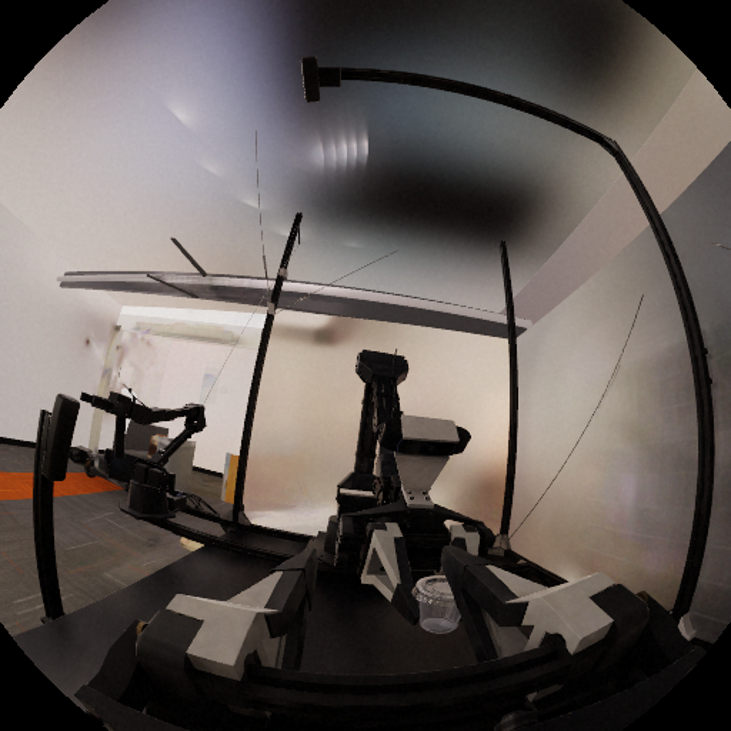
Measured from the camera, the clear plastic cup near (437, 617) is 155mm away.
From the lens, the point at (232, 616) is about 53mm away.
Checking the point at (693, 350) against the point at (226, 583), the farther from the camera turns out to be the point at (226, 583).
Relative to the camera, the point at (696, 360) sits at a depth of 235mm.
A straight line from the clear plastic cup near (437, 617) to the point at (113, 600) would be 404mm long.
